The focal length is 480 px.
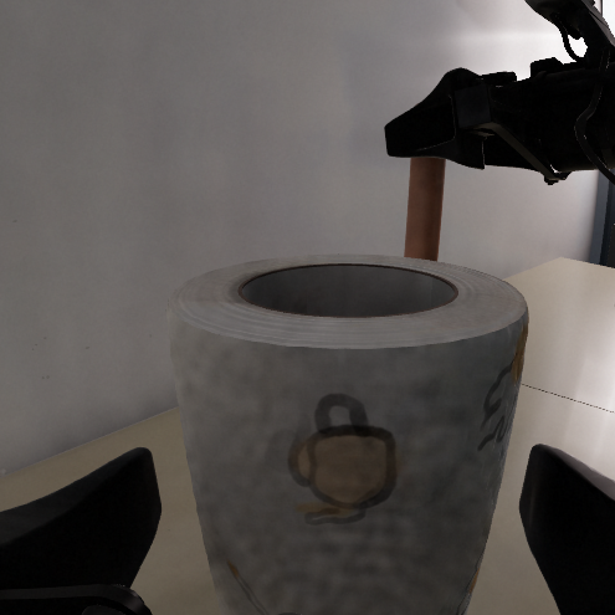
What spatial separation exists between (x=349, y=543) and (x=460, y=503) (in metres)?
0.02

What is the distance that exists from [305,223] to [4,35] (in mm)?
443

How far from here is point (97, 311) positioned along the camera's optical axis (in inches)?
18.11

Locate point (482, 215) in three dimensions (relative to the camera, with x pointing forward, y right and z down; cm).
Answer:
(107.7, 40.9, -22.3)

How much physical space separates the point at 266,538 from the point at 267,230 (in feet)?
1.78

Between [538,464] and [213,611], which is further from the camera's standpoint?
[213,611]

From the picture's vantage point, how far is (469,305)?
92mm

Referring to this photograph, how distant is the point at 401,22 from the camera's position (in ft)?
2.36

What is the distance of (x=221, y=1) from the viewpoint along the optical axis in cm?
48.0

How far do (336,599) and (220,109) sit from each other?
1.735 ft

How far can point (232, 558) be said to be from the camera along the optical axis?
0.10m

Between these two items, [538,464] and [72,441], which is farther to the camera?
[72,441]

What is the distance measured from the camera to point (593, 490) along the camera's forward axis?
0.08 meters

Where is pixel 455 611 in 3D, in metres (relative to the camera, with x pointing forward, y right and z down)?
(0.101, 0.037, 0.077)

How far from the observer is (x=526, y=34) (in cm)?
112.2

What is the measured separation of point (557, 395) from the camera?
58.0cm

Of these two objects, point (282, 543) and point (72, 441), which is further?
point (72, 441)
